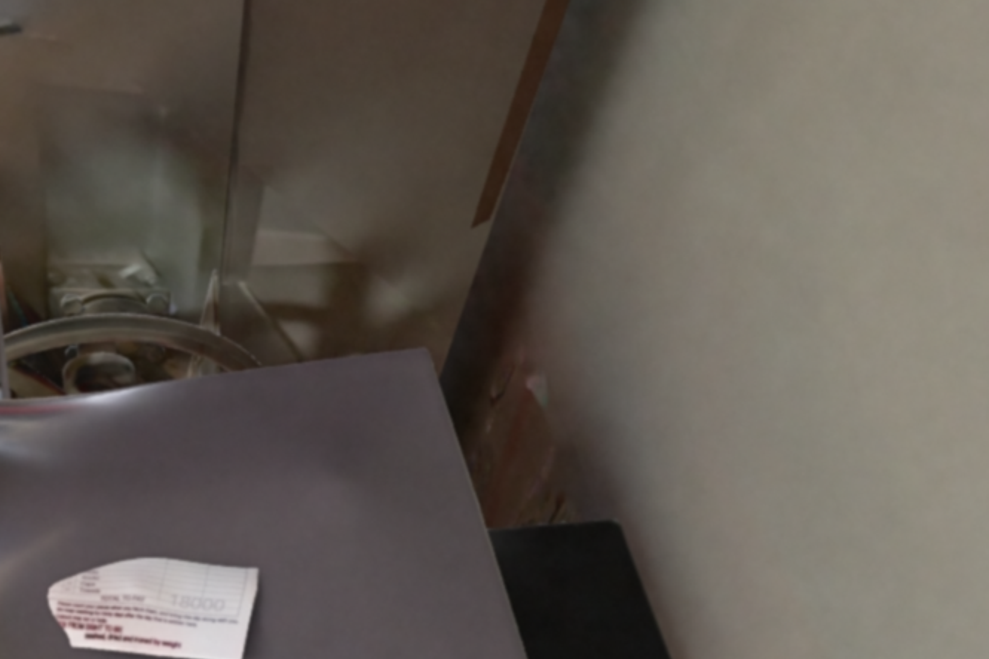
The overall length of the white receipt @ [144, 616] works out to 99 mm.
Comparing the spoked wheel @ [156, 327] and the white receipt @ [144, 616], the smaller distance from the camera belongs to the white receipt.
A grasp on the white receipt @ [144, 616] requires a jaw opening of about 51 mm.
